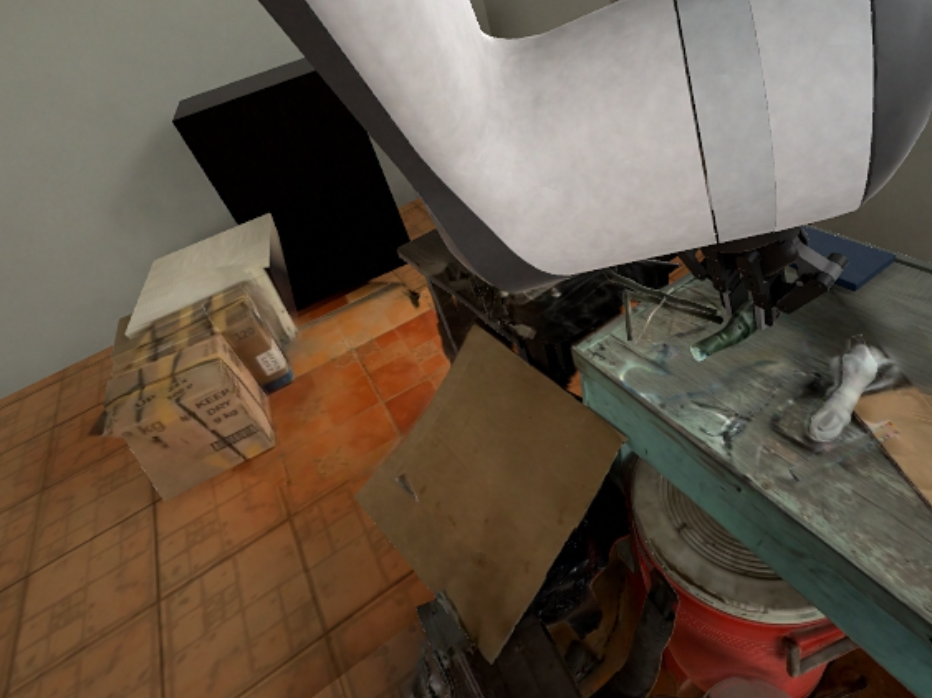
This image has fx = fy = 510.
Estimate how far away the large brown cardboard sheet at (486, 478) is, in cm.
90.7
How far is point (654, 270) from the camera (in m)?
0.928
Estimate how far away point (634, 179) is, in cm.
16.7
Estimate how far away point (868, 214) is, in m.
1.583
